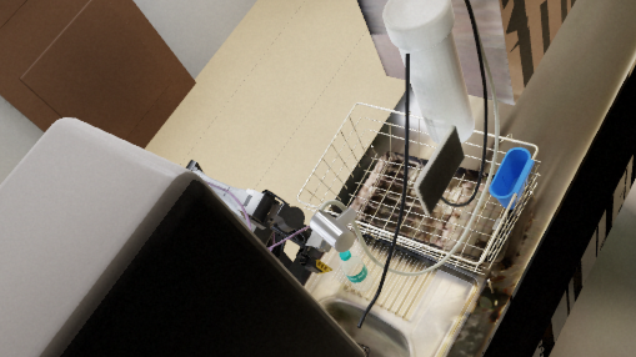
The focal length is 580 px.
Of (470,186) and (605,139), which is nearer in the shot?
(470,186)

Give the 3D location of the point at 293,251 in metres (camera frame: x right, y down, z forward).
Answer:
(-0.124, 0.360, 2.866)

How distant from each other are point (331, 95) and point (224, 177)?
77.7 cm

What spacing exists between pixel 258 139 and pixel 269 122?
4.83 inches

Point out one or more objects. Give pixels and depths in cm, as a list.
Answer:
- blue cutlery holder [515,161]: 148.7 cm

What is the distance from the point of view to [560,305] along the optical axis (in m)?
2.06

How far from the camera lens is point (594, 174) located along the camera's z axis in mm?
2246

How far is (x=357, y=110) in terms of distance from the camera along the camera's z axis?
322.4 centimetres

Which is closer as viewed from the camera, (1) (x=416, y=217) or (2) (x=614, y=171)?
(1) (x=416, y=217)

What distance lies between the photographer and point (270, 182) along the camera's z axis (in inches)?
124.56

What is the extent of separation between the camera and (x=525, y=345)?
1995 mm

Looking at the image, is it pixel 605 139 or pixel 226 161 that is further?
pixel 226 161

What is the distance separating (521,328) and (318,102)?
1.79 m

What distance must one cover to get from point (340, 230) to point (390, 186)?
995mm

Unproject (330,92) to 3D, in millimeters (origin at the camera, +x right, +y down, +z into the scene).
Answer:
(71, -494, 3375)

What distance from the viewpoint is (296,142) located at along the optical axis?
325.6 cm

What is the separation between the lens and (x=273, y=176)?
3182 mm

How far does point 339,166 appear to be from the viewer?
10.022 feet
